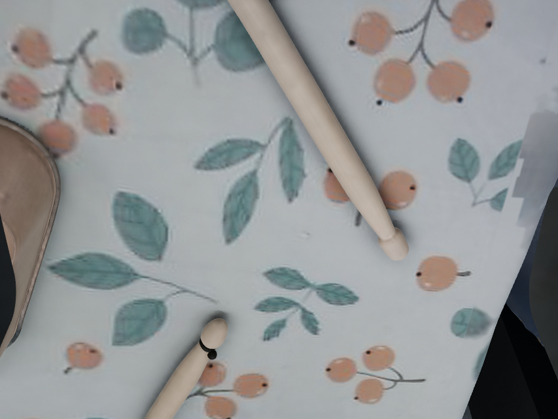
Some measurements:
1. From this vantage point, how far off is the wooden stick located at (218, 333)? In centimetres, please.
Roughly 46.0 cm
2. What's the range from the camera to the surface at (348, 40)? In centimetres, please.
Roughly 37.8 cm
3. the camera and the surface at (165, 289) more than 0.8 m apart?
No
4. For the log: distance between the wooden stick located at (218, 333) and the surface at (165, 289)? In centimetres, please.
Roughly 4.1 cm
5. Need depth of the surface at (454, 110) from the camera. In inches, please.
Roughly 15.7 in
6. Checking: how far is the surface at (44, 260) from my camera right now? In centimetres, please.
Roughly 44.7 cm
